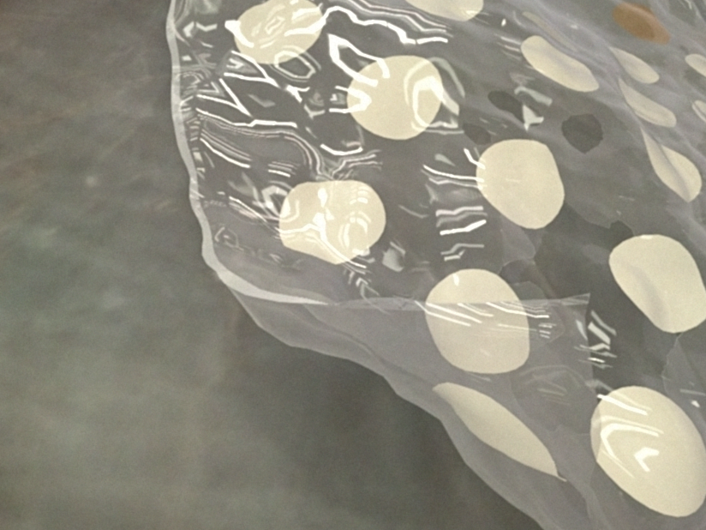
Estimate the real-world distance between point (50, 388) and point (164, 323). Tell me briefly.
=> Best guess: 2.9cm.
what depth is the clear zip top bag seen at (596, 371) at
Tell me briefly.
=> Close to 13.0cm.
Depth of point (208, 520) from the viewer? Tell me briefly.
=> It's roughly 11.4cm from the lens.
